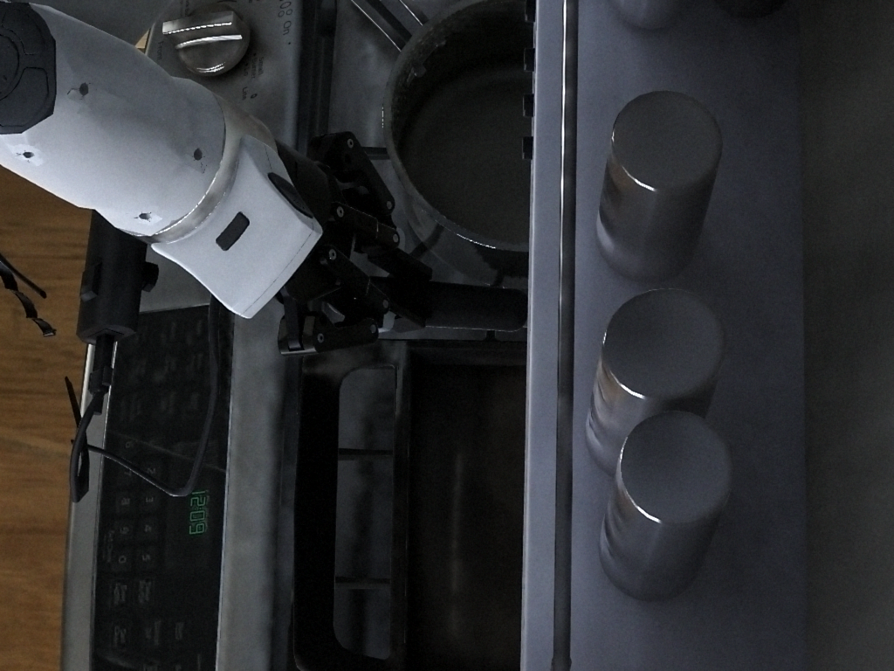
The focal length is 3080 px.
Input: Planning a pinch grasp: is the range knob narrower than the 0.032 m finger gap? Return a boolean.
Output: False
